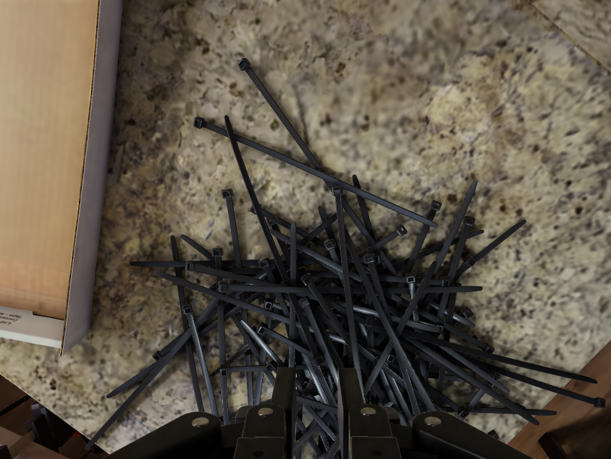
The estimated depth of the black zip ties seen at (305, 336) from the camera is 33.1cm.
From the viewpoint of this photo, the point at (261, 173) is 34.5cm away.
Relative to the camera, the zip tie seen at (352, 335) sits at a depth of 32.7cm.
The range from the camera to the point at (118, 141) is 35.0cm.
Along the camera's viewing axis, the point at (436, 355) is 34.3cm out.
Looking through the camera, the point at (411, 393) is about 33.0cm away.
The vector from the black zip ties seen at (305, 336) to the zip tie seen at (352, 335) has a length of 3.3cm.
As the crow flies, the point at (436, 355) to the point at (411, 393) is 3.4cm.
